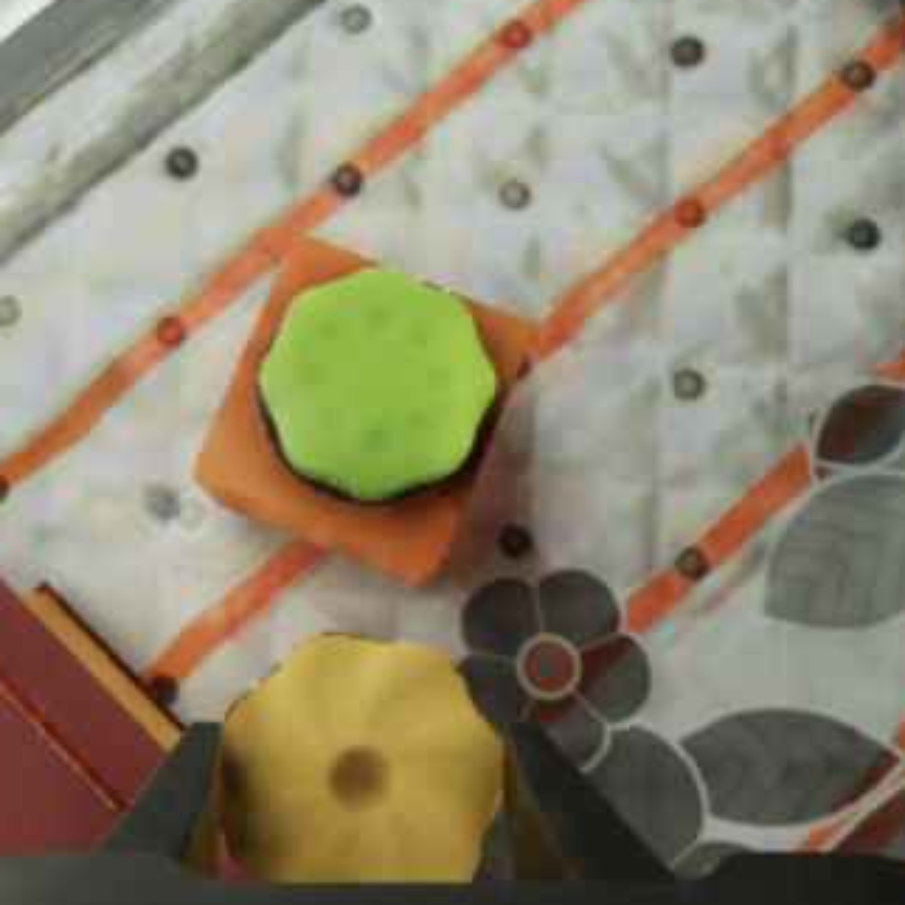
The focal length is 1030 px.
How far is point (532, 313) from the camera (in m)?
0.283
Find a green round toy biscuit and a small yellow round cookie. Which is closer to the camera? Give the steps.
Green round toy biscuit: pixel (369, 358), depth ~ 20.3 cm
Small yellow round cookie: pixel (327, 768), depth ~ 14.3 cm
Comparison: 14.3 < 20.3
Answer: small yellow round cookie
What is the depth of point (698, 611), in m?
0.273
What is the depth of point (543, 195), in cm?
28.7
